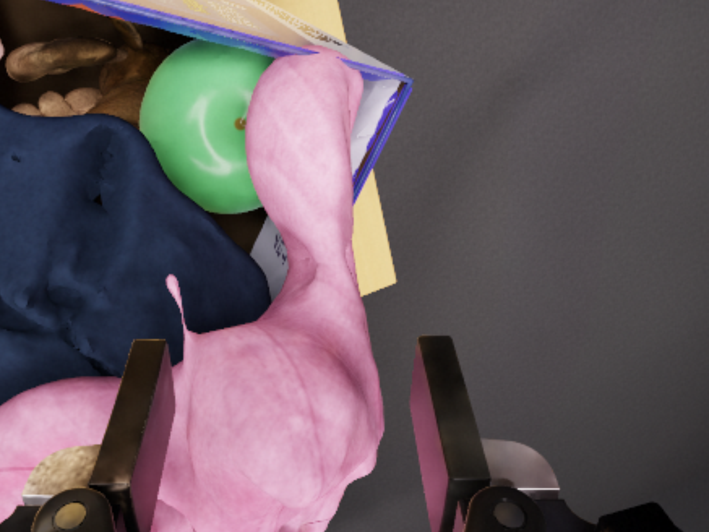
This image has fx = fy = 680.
Comparing the spot at pixel column 521, row 354 with the pink cloth at column 287, row 394, the nearer to the camera is the pink cloth at column 287, row 394.
Comparing the spot at pixel column 440, row 524 with the spot at pixel column 508, row 127, the nearer to the camera is the spot at pixel column 440, row 524.
Comparing the spot at pixel column 614, row 224 with the spot at pixel column 549, row 101, the nearer to the camera is the spot at pixel column 549, row 101.
The z-distance from the camera to the spot at pixel column 601, row 179 is 5 ft.
The spot at pixel column 500, row 263 appears at a camera distance of 6 ft.
A straight line from the pink cloth at column 287, row 394 to the spot at pixel column 508, row 127 would be 5 ft long.
The real-world distance between the spot at pixel column 500, row 263 and the spot at pixel column 614, row 224 is approximately 1 ft.
